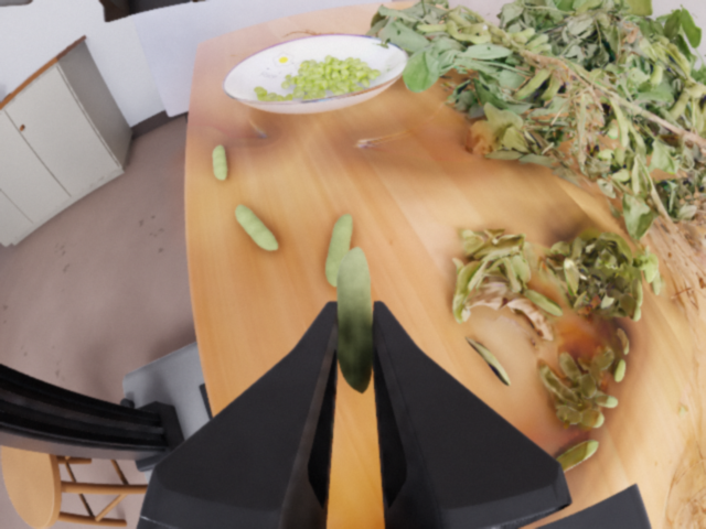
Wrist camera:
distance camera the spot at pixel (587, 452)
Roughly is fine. 4 inches
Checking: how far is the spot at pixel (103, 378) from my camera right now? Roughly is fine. 34 inches
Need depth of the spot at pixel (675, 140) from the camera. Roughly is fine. 6 inches
